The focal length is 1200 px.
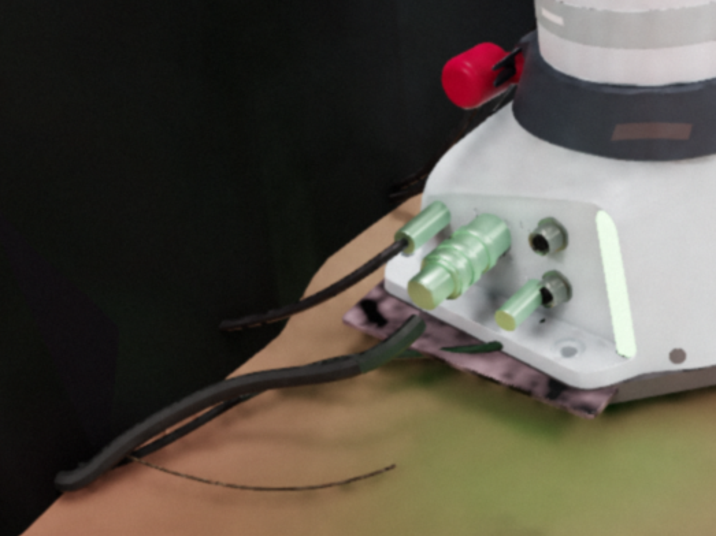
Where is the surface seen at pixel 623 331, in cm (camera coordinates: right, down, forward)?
(12.4, 3.0, 56.0)

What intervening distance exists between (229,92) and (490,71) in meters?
0.136

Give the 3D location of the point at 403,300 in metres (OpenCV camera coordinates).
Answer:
(0.025, 0.018, 0.654)

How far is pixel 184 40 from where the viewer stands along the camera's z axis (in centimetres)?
58.4

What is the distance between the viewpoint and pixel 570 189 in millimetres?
552

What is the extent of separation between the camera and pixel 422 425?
23.52 inches

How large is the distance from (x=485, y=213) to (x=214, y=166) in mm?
142

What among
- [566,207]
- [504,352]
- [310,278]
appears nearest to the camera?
[566,207]

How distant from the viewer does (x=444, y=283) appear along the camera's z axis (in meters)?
0.561

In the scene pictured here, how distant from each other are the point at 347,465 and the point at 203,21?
0.231m

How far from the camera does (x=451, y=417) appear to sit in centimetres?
59.9

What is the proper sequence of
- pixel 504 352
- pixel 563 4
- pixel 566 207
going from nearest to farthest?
pixel 563 4, pixel 566 207, pixel 504 352

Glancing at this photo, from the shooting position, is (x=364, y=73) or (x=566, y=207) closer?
(x=566, y=207)

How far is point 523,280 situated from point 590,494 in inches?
4.60

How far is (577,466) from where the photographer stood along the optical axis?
0.556 meters

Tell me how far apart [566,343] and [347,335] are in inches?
5.48

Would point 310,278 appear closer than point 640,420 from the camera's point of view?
No

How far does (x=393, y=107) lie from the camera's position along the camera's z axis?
762 millimetres

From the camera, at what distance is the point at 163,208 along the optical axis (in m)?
0.597

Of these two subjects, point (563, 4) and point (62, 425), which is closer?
point (563, 4)

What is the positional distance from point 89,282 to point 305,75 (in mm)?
190

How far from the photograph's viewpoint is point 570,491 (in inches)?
21.37

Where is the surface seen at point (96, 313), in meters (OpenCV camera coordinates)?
(-0.129, 0.023, 0.587)
